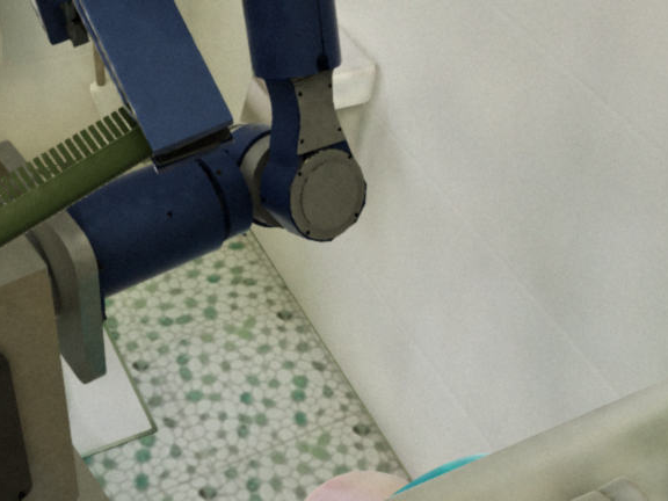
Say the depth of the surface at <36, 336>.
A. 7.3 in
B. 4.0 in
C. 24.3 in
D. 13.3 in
C. 24.3 in
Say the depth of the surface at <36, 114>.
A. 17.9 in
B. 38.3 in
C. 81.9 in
C. 81.9 in
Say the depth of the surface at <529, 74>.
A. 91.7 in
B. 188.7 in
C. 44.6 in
C. 44.6 in
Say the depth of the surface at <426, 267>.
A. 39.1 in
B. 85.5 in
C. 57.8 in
C. 57.8 in
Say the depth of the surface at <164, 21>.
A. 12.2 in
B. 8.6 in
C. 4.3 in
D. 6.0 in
A. 12.2 in
